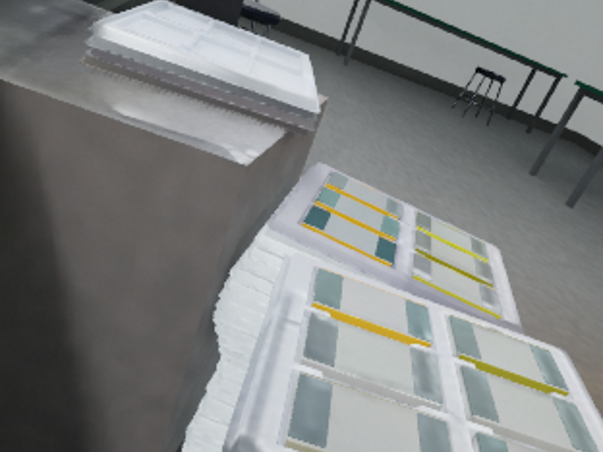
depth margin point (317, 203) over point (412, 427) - 0.307 m.
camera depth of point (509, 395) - 0.418 m.
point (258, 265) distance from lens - 0.584 m.
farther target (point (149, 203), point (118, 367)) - Point (118, 367).
